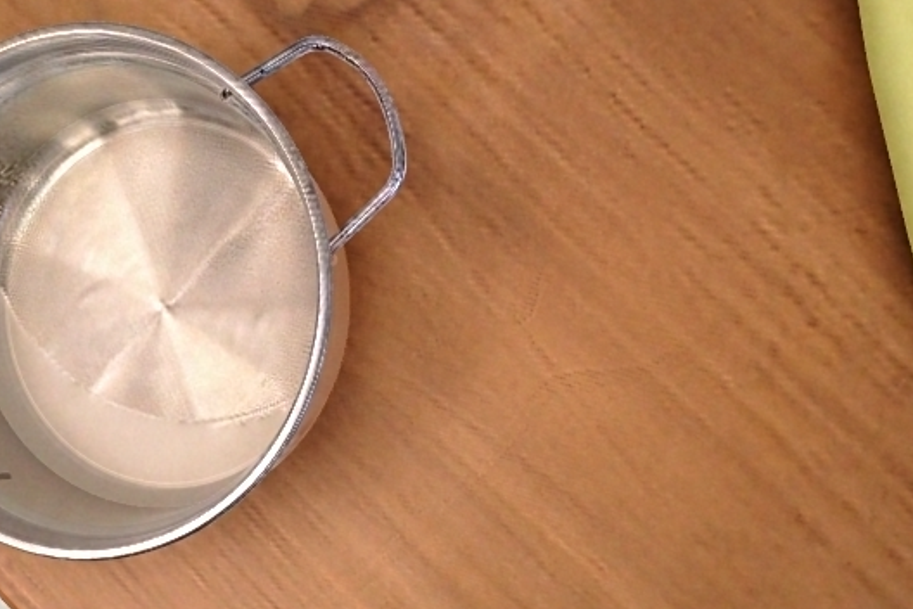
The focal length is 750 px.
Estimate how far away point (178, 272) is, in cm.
16.8
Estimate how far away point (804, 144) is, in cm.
14.8
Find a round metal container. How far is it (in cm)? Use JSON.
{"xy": [182, 289], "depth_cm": 16.8}
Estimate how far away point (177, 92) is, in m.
0.16
